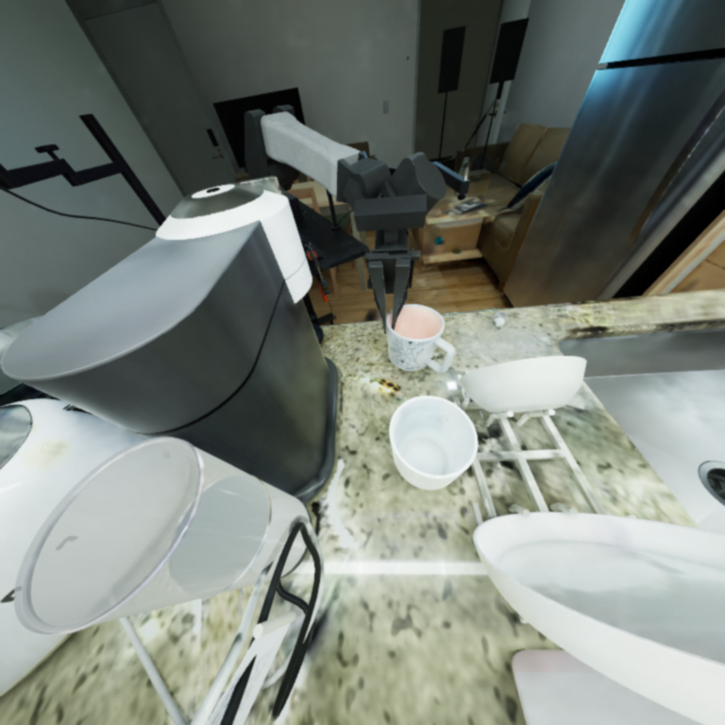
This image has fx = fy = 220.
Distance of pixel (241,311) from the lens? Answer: 162 mm
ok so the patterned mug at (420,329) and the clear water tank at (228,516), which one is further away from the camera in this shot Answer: the patterned mug
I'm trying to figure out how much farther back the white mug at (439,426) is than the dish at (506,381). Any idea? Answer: 50 mm
